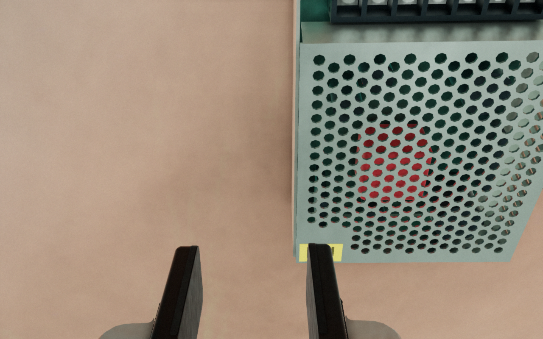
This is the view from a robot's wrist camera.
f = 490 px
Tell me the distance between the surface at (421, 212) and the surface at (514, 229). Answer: 4.7 centimeters.
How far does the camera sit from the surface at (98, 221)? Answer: 26.8 centimeters.
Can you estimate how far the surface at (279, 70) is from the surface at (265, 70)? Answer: 0.6 centimeters.
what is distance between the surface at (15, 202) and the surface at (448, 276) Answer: 25.0 centimeters.
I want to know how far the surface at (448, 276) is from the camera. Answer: 29.3 centimeters.
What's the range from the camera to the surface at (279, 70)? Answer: 20.8 centimeters.
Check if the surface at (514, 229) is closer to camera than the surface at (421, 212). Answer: Yes.
